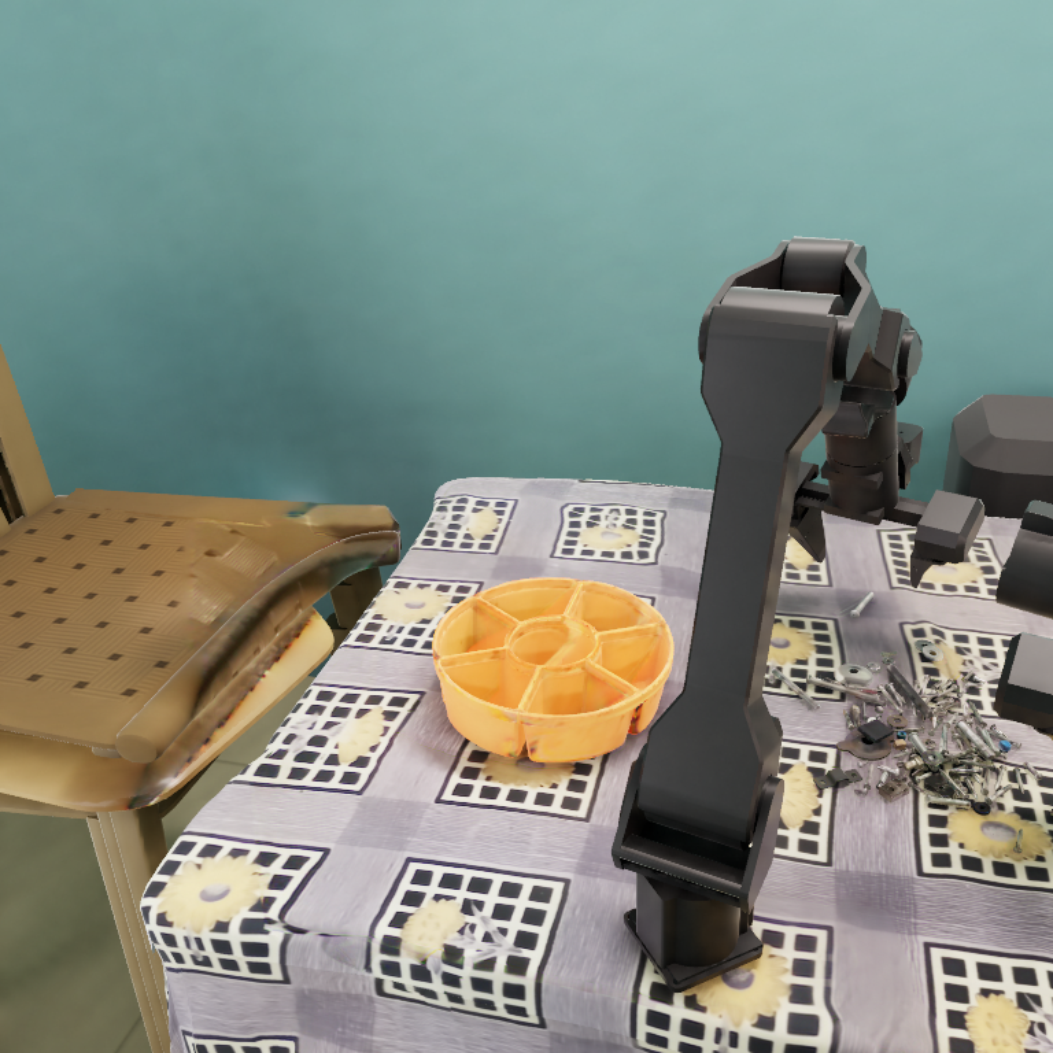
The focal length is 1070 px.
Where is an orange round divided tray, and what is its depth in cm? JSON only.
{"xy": [551, 632], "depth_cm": 91.8}
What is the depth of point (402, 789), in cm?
80.9
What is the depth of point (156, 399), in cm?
181.3
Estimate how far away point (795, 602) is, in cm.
102.8
